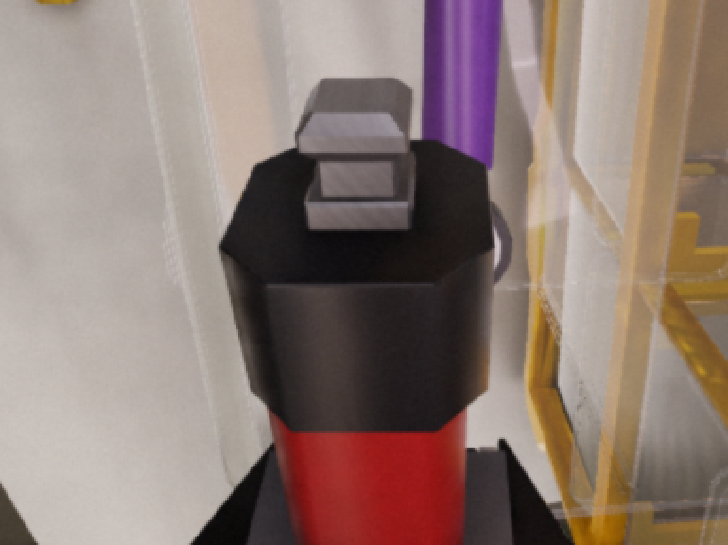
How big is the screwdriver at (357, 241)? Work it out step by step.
True size ≈ 3.1 cm
Edges: (357, 77), (357, 432)
Apparent size = 432 − 77 = 355 px
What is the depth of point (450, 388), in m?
0.062
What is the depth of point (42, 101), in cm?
29.5
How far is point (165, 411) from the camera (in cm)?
36.7
